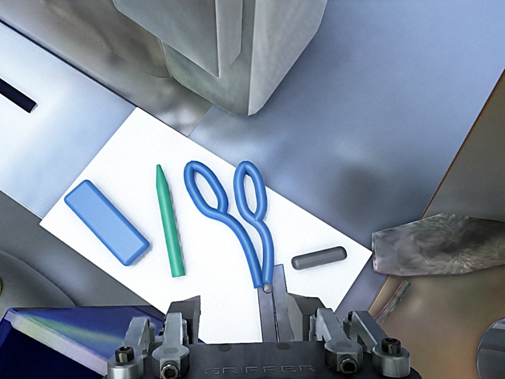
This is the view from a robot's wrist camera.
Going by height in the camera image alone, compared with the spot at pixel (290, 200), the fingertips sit lower.
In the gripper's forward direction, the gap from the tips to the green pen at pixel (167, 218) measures 41 millimetres.
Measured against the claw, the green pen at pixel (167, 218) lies left.
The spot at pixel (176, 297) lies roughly 55 millimetres from the fingertips.
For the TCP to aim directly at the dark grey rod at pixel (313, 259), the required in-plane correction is 48 millimetres to the right and 18 millimetres up.
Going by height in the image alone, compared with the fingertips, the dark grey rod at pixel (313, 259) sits higher.
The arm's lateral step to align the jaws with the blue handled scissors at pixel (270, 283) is 20 millimetres to the right.
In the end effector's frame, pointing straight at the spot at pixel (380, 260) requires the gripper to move up.
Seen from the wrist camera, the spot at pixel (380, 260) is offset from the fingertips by 95 millimetres to the right.
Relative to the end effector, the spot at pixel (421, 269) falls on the right.
